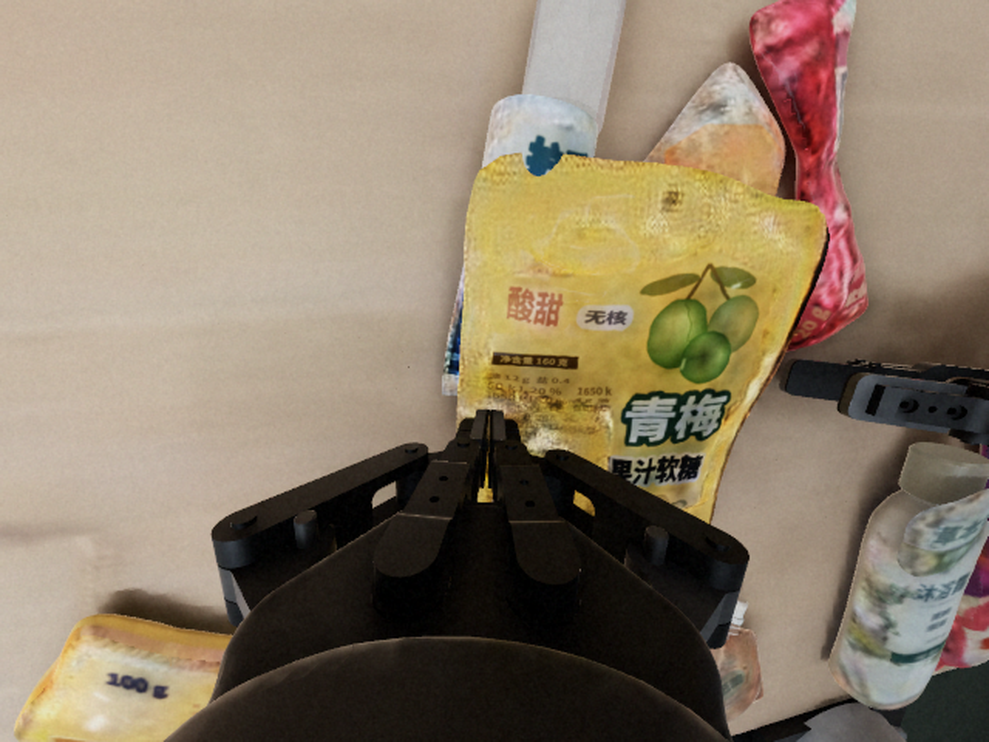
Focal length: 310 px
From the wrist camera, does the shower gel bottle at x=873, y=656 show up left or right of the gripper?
Right

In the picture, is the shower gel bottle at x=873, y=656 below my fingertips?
Yes

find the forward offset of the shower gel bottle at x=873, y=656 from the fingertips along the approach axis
1.9 in

